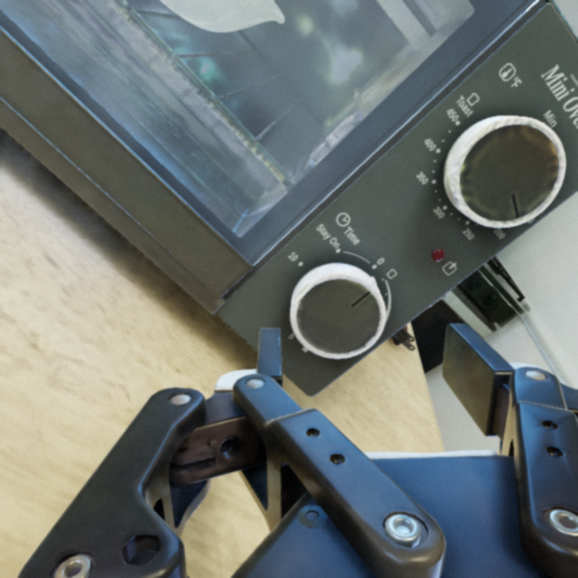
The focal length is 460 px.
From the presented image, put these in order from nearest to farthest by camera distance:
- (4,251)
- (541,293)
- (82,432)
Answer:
(82,432) < (4,251) < (541,293)

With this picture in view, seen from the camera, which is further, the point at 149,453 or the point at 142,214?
the point at 142,214

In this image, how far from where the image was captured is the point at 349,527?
0.241 ft

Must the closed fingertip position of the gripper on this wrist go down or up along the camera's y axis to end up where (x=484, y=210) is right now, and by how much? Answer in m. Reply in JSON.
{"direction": "up", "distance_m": 0.051}

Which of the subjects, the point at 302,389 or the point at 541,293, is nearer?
the point at 302,389

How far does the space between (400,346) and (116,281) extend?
12.66 inches

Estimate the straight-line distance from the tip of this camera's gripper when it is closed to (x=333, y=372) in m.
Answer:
0.07

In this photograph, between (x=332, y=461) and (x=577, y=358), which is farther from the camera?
(x=577, y=358)

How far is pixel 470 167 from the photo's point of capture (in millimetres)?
179

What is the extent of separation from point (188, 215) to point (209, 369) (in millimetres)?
77

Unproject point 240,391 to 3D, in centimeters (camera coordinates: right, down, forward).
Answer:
(-1.2, 2.6, 11.6)

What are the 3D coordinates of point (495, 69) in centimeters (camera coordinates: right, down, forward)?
(8.0, -8.5, 18.1)

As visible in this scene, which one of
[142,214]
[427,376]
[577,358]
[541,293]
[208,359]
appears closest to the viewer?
[142,214]

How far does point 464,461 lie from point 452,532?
19 millimetres

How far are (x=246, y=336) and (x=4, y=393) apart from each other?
0.11 metres

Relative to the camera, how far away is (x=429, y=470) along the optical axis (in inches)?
3.62

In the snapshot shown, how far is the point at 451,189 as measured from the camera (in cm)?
18.5

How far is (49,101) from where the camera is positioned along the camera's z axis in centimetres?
18.9

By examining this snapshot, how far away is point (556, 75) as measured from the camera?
181mm

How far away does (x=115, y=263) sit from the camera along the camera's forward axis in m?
0.23

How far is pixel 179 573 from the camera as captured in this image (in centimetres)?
7.1

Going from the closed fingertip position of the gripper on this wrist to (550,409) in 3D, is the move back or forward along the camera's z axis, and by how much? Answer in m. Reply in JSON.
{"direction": "back", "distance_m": 0.072}

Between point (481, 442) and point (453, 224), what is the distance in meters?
1.59

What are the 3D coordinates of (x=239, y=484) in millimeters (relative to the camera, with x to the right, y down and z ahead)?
(-21, 85, 201)

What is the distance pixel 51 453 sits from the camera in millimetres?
150

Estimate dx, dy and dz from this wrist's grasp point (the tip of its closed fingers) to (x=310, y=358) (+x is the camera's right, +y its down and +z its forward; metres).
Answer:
(-0.016, 0.014, 0.060)

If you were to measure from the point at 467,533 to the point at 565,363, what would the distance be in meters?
1.72
